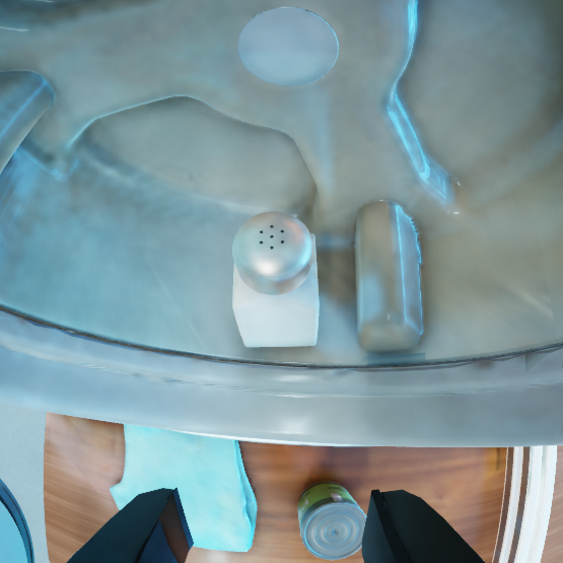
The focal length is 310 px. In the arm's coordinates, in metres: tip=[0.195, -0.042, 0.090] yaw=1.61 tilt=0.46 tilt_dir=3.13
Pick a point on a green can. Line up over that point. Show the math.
Green can: at (318, 505)
Where the gripper would land: (279, 443)
Offset right in the picture ≈ 0.026 m
Offset up in the picture ≈ -0.036 m
Picture right, in the arm's axes = (cos(yaw), sin(yaw)) = (cos(1.61), sin(1.61)) = (-0.039, 0.999)
Picture up, in the arm's axes = (-sin(yaw), cos(yaw)) = (-0.999, -0.039)
Move = offset right · picture right + offset up · picture up = 0.026 · (-0.039, 0.999) + (-0.036) · (-0.999, -0.039) = (0.035, 0.027) m
Target = tip + move = (0.195, -0.042) + (0.035, 0.027) = (0.230, -0.015) m
Distance to move = √(0.035² + 0.027²) = 0.044 m
Lined up before moving (within 0.02 m)? 0.044 ≥ 0.02, so no
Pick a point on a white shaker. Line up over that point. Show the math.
White shaker: at (271, 263)
Where the gripper would land: (279, 443)
Offset right in the picture ≈ 0.000 m
Offset up in the picture ≈ 0.072 m
Picture right, in the arm's axes = (cos(yaw), sin(yaw)) = (cos(1.61), sin(1.61)) = (-0.039, 0.999)
Picture up, in the arm's axes = (-sin(yaw), cos(yaw)) = (-0.999, -0.039)
Move = offset right · picture right + offset up · picture up = 0.000 · (-0.039, 0.999) + 0.072 · (-0.999, -0.039) = (-0.072, -0.003) m
Target = tip + move = (0.195, -0.042) + (-0.072, -0.003) = (0.123, -0.045) m
Distance to move = √((-0.072)² + (-0.003)²) = 0.072 m
Lined up before moving (within 0.02 m)? 0.072 ≥ 0.02, so no
